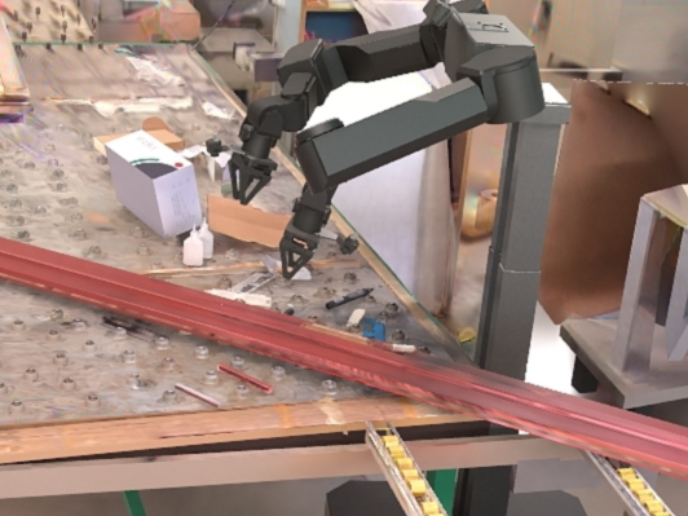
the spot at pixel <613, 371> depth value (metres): 4.09
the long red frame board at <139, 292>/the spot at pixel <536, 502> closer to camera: long red frame board at <139, 292>
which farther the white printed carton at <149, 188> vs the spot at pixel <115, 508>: spot at pixel <115, 508>
